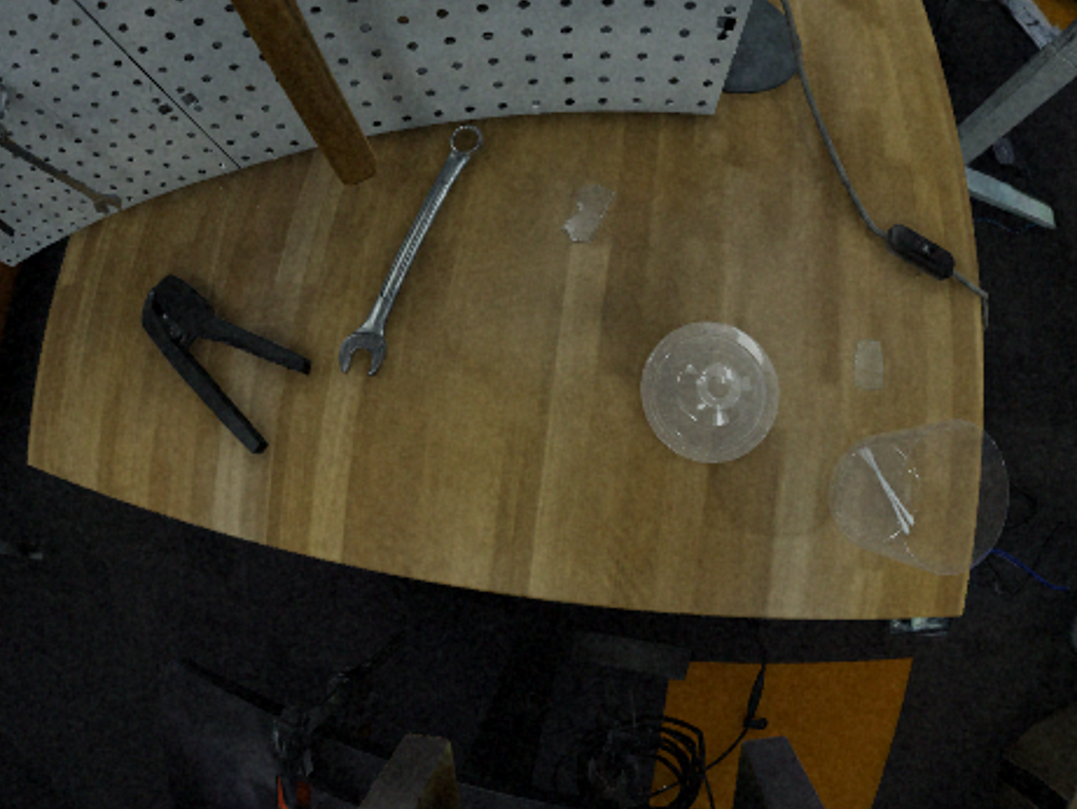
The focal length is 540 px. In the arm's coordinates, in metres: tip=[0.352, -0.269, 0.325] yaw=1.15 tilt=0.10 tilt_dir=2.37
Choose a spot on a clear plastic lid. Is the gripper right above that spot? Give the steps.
Clear plastic lid: pixel (732, 408)
Spot straight below the gripper: (590, 549)
Offset right in the image: about 0.089 m
Offset up in the image: about 0.090 m
Image right, in the arm's axes = (cos(yaw), sin(yaw)) = (cos(1.15), sin(1.15)) = (0.408, 0.913)
Image up, in the arm's axes = (-sin(yaw), cos(yaw)) = (-0.913, 0.408)
Move = offset right * image right + offset up * image up = 0.089 * (0.408, 0.913) + 0.090 * (-0.913, 0.408) = (-0.046, 0.118) m
Goal = tip + move = (0.352, -0.269) + (-0.046, 0.118) = (0.306, -0.151) m
Length of the move = sqrt((-0.046)^2 + 0.118^2) = 0.127 m
Lined up (within 0.02 m)? 0.127 >= 0.02, so no
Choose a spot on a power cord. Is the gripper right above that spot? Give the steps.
Power cord: pixel (937, 265)
Spot straight below the gripper: (590, 549)
Offset right in the image: about 0.271 m
Offset up in the image: about 0.205 m
Image right, in the arm's axes = (cos(yaw), sin(yaw)) = (cos(1.15), sin(1.15)) = (0.408, 0.913)
Image up, in the arm's axes = (-sin(yaw), cos(yaw)) = (-0.913, 0.408)
Move = offset right * image right + offset up * image up = 0.271 * (0.408, 0.913) + 0.205 * (-0.913, 0.408) = (-0.077, 0.331) m
Goal = tip + move = (0.352, -0.269) + (-0.077, 0.331) = (0.275, 0.062) m
Length of the move = sqrt((-0.077)^2 + 0.331^2) = 0.340 m
Lined up (within 0.02 m)? 0.340 >= 0.02, so no
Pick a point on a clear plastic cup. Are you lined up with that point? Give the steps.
Clear plastic cup: pixel (942, 478)
Spot straight below the gripper: (590, 549)
Offset right in the image: about 0.242 m
Offset up in the image: about 0.042 m
Image right, in the arm's axes = (cos(yaw), sin(yaw)) = (cos(1.15), sin(1.15)) = (0.408, 0.913)
Image up, in the arm's axes = (-sin(yaw), cos(yaw)) = (-0.913, 0.408)
Move = offset right * image right + offset up * image up = 0.242 * (0.408, 0.913) + 0.042 * (-0.913, 0.408) = (0.060, 0.238) m
Goal = tip + move = (0.352, -0.269) + (0.060, 0.238) = (0.412, -0.031) m
Length of the move = sqrt(0.060^2 + 0.238^2) = 0.245 m
Lined up (within 0.02 m)? 0.245 >= 0.02, so no
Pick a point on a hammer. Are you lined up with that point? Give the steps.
Hammer: pixel (290, 57)
Spot straight below the gripper: (590, 549)
Offset right in the image: about -0.154 m
Offset up in the image: about 0.254 m
Image right, in the arm's axes = (cos(yaw), sin(yaw)) = (cos(1.15), sin(1.15)) = (0.408, 0.913)
Image up, in the arm's axes = (-sin(yaw), cos(yaw)) = (-0.913, 0.408)
Move = offset right * image right + offset up * image up = -0.154 * (0.408, 0.913) + 0.254 * (-0.913, 0.408) = (-0.295, -0.037) m
Goal = tip + move = (0.352, -0.269) + (-0.295, -0.037) = (0.057, -0.306) m
Length of the move = sqrt((-0.295)^2 + (-0.037)^2) = 0.297 m
Lined up (within 0.02 m)? 0.297 >= 0.02, so no
